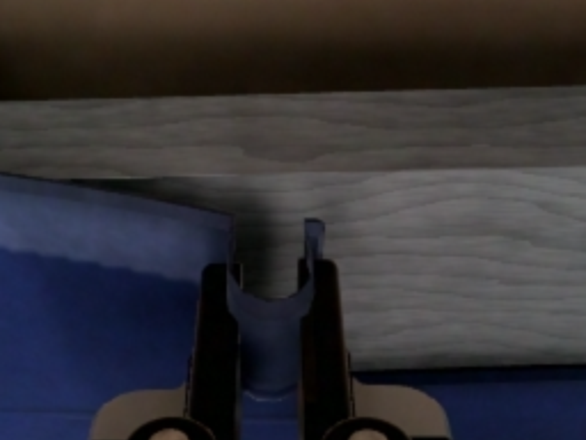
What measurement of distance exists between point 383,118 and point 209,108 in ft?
0.098

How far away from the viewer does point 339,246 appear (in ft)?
0.554

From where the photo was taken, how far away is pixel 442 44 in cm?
23.2

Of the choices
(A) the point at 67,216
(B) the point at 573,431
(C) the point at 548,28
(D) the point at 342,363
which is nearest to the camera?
(D) the point at 342,363

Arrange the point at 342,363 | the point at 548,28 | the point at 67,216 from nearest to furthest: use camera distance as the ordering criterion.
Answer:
the point at 342,363 → the point at 67,216 → the point at 548,28

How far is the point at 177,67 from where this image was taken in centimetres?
23.6

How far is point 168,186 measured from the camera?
157 mm

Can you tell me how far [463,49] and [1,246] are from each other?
12.5 centimetres

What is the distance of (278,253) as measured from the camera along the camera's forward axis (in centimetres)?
17.0

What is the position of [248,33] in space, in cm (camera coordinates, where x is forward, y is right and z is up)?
(22.9, -1.1, 4.4)

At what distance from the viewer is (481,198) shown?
16.0 centimetres

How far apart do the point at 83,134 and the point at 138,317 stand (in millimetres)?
33

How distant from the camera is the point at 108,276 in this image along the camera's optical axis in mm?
161

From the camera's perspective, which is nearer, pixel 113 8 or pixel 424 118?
pixel 424 118

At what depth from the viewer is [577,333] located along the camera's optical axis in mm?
189

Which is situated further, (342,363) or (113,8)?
(113,8)

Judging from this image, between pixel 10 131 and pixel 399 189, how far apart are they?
0.067m

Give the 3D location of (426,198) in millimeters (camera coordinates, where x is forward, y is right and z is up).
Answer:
(160, 22, 4)

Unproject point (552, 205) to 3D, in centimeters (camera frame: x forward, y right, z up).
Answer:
(16.2, 4.3, 0.2)

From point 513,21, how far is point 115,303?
0.119 meters

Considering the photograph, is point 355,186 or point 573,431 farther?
point 573,431

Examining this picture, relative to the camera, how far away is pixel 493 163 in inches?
6.14
